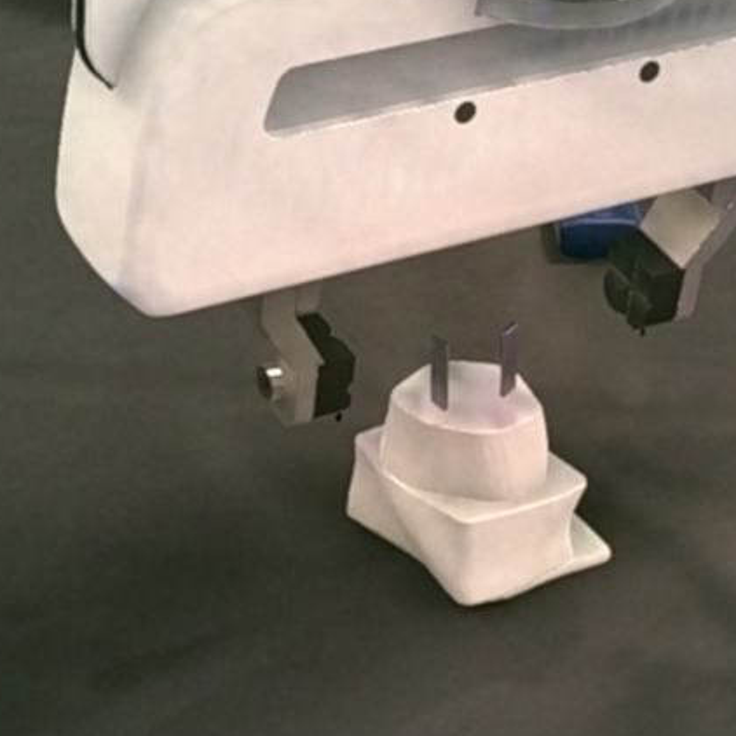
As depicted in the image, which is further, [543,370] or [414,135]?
[543,370]

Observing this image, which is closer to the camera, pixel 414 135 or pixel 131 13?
pixel 131 13

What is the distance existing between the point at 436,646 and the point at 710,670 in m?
0.062

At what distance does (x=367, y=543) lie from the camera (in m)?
0.643

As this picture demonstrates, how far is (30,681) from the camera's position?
0.593 m

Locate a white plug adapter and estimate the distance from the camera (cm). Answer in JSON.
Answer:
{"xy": [494, 480], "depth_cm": 60.8}

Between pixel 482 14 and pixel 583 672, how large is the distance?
154 mm

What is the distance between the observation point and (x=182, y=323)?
74.3 centimetres

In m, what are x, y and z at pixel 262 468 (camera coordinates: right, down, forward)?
(-0.026, 0.025, 0.674)

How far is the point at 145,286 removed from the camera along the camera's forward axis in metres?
0.529

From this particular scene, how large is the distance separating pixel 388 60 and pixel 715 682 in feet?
0.531

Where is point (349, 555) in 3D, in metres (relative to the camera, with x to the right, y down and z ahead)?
(-0.004, 0.045, 0.638)

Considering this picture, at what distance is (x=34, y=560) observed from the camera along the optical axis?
0.636 metres

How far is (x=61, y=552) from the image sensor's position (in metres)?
0.639

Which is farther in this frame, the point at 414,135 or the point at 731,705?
the point at 731,705

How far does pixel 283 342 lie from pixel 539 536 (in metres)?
0.087

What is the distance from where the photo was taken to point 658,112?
573 mm

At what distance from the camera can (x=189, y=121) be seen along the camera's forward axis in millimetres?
510
